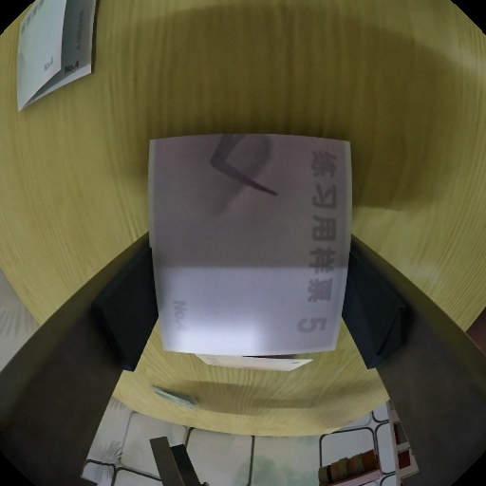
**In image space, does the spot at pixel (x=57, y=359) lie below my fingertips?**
Yes.

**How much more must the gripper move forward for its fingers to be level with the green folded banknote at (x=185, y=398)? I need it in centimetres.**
Around 8.2cm forward.

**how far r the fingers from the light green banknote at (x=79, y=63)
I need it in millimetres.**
I'd put it at 122mm.

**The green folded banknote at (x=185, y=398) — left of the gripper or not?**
yes

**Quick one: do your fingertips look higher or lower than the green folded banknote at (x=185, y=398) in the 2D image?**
In the 2D image, the fingertips appear higher than the green folded banknote at (x=185, y=398).

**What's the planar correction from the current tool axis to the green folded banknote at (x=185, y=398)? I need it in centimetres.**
You'd move 8.7cm left and 27.3cm down.

